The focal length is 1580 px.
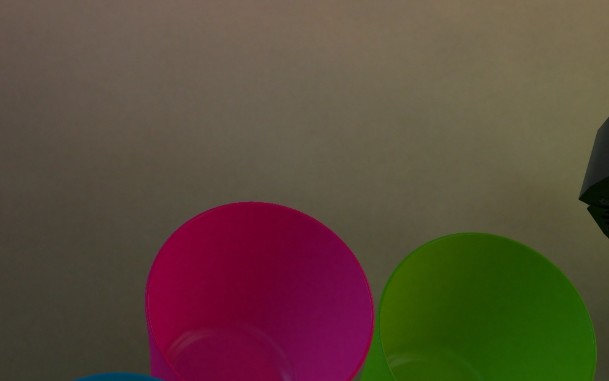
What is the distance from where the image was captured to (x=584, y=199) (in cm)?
50.0

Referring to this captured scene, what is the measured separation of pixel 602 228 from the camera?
51.8 centimetres

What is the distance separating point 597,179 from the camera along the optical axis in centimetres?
48.4

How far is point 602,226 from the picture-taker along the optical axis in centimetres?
51.6

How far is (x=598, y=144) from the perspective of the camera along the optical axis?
1.634ft

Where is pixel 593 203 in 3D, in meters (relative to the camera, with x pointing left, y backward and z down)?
(-0.091, -0.500, 0.004)

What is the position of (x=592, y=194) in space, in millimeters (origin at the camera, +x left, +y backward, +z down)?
(-90, -494, 1)

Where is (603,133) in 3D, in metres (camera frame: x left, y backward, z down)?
(-0.094, -0.496, -0.018)

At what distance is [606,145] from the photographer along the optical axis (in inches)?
19.19

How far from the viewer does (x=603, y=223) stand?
1.685 ft

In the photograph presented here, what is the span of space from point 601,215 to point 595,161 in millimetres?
25

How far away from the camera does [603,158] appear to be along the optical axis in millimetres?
485

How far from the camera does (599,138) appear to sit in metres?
0.500
